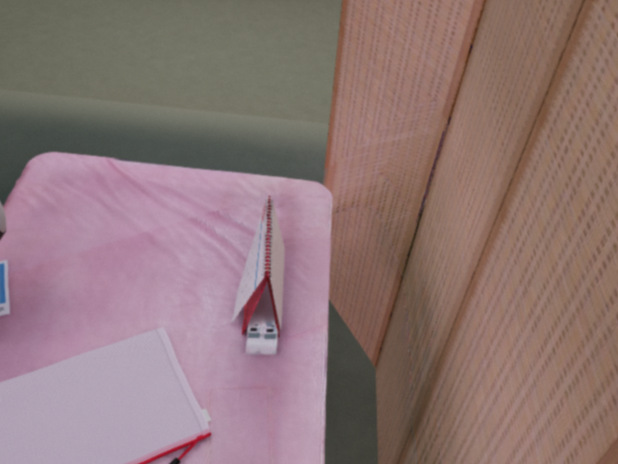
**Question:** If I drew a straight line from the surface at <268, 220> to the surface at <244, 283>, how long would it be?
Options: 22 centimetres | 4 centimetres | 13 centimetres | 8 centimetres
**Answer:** 13 centimetres

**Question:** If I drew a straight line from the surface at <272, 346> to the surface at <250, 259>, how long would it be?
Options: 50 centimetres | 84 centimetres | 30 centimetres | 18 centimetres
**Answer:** 18 centimetres

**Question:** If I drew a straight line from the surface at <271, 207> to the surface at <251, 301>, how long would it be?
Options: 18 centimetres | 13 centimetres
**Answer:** 18 centimetres

